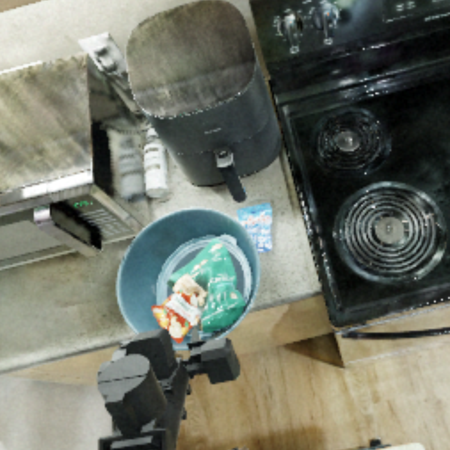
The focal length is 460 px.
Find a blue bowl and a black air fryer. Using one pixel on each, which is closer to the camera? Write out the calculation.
Blue bowl: pixel (160, 235), depth ≈ 101.4 cm
Black air fryer: pixel (189, 88), depth ≈ 89.0 cm
Depths: 89.0 < 101.4
Closer: black air fryer
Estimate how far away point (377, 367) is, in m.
1.767
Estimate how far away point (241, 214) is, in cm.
109.1
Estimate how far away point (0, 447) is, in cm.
115.5
